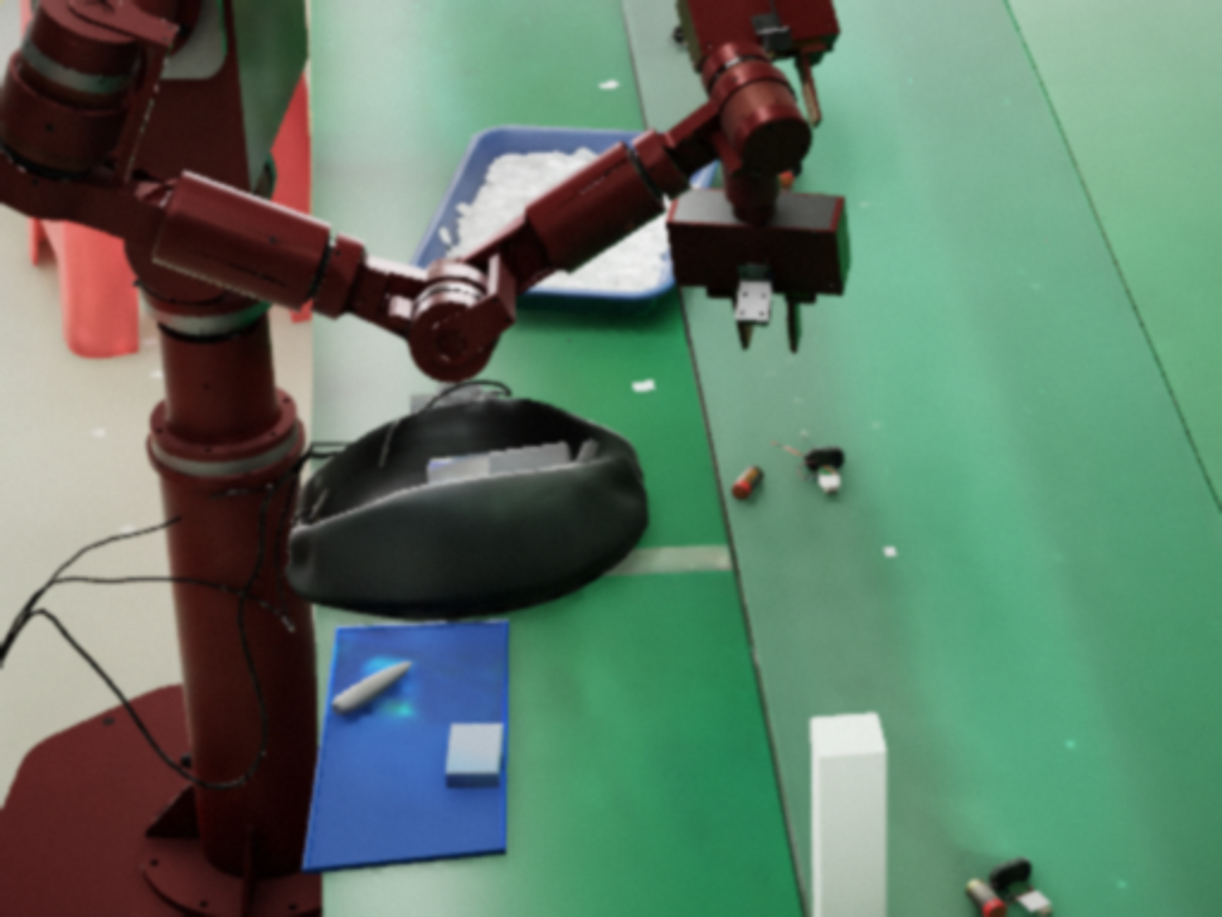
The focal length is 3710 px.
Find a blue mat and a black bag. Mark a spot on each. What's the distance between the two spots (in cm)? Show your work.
Blue mat: pixel (404, 810), depth: about 276.7 cm
Black bag: pixel (574, 538), depth: about 301.8 cm
Gap in the image plane: about 23.3 cm
Depth gap = 301.8 - 276.7 = 25.1 cm
Distance = sqrt(gap in the image plane^2 + depth gap^2) = sqrt(23.3^2 + 25.1^2) = 34.2 cm
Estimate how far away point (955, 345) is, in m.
3.343
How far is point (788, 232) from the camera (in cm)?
299.8
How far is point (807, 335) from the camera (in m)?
3.376
